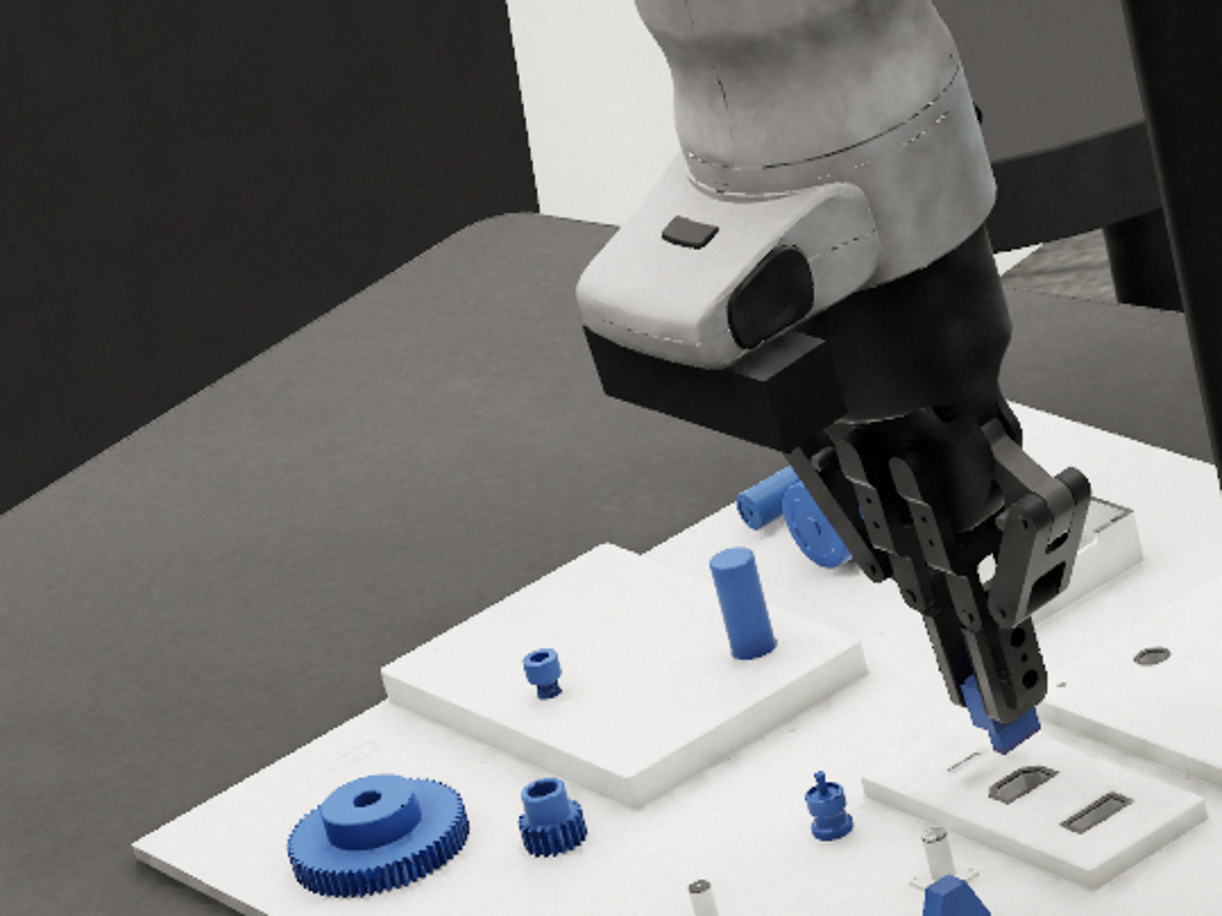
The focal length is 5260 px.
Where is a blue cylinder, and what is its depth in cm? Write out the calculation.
Pixel: (733, 604)
Opposite edges: (728, 548), (756, 659)
Span in the image = √((756 - 728)² + (659 - 548)²) = 114 px
Physical span ≈ 4.0 cm
Distance = focal length × physical span / span in the image = 5260 × 4.0 / 114 = 184.6 cm
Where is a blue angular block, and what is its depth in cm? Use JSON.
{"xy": [944, 910], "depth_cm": 162.7}
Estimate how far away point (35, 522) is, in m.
2.121
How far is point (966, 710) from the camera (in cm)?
176.1
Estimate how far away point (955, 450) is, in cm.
161.5
